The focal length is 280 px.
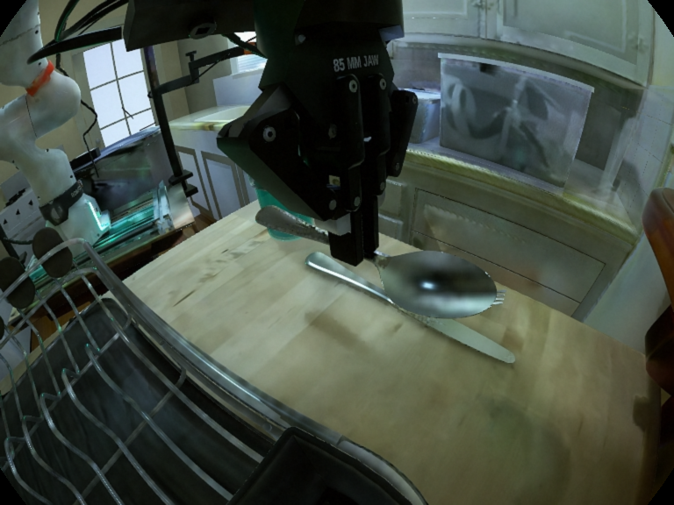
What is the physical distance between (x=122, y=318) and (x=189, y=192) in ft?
2.19

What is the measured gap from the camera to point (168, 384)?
5.86 inches

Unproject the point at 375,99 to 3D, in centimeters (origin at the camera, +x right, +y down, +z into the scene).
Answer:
(1.9, -7.5, 11.9)

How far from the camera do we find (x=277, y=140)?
3.54 inches

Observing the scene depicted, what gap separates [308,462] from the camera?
0.06 m

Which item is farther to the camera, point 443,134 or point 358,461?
point 443,134

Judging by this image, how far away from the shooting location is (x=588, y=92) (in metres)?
0.34

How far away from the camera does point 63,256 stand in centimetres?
19.2

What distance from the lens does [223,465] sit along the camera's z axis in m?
0.13

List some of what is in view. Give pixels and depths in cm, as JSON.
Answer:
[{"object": "spoon", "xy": [456, 291], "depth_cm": 14.1}, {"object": "translucent storage box", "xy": [498, 97], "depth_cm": 50.7}, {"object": "storage box lid", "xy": [585, 87], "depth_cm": 33.5}]

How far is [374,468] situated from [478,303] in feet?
0.31

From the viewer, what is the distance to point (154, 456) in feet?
0.42

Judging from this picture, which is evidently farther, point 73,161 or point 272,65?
point 73,161

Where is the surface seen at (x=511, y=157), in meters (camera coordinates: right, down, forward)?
(0.438, -0.239, 0.569)

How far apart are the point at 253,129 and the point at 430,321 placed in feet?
0.73

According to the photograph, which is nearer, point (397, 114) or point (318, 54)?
point (318, 54)

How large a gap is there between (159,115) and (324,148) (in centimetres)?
80.1

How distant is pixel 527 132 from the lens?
19.81 inches
